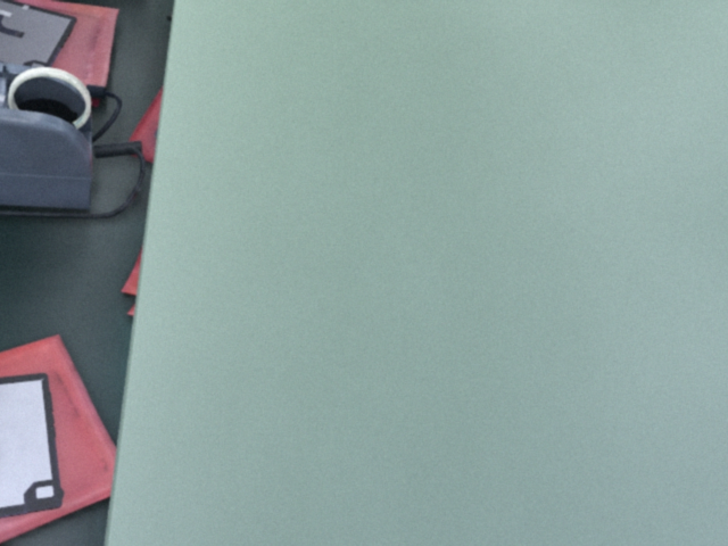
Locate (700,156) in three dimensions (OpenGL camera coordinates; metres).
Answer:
(0.214, 0.074, -0.553)

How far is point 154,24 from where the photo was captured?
1351 millimetres

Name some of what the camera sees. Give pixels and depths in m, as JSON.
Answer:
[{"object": "white tape roll", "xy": [40, 72], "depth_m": 0.947}, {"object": "black power cord", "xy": [96, 93], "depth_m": 1.149}]

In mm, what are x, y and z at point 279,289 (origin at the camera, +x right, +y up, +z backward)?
(-38, -7, -385)

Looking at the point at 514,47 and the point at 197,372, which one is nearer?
the point at 197,372

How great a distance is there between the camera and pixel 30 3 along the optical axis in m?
1.24

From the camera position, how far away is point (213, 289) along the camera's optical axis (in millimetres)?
375

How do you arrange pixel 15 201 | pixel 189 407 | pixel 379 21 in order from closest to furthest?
pixel 189 407 < pixel 379 21 < pixel 15 201

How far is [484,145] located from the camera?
499mm

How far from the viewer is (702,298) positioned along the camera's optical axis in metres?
0.46

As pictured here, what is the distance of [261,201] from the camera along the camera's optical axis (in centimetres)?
41.9

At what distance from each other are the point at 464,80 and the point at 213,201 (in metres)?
0.21

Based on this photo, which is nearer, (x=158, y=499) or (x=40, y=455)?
(x=158, y=499)

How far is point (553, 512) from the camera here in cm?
34.7

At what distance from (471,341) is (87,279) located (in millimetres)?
700

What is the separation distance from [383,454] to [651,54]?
0.42m

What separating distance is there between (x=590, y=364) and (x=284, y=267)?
0.15 metres

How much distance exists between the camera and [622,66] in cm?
60.4
